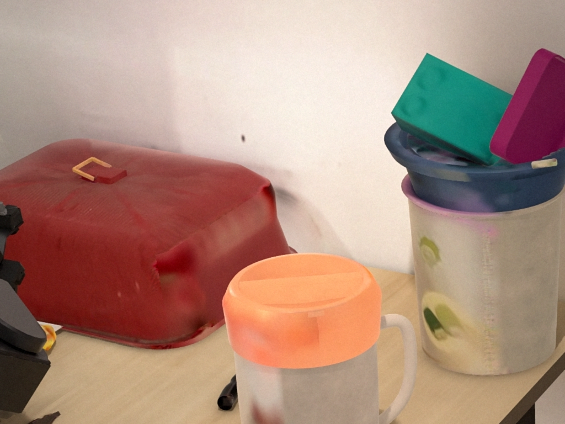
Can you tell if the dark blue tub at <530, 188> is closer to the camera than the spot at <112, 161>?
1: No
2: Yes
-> 2
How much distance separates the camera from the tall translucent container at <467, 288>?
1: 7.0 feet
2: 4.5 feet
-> 1
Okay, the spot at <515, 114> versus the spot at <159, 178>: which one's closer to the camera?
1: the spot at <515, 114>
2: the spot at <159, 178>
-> 1
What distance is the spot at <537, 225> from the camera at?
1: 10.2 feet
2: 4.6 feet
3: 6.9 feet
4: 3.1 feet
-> 3
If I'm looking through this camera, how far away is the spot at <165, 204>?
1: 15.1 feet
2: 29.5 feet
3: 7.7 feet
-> 3
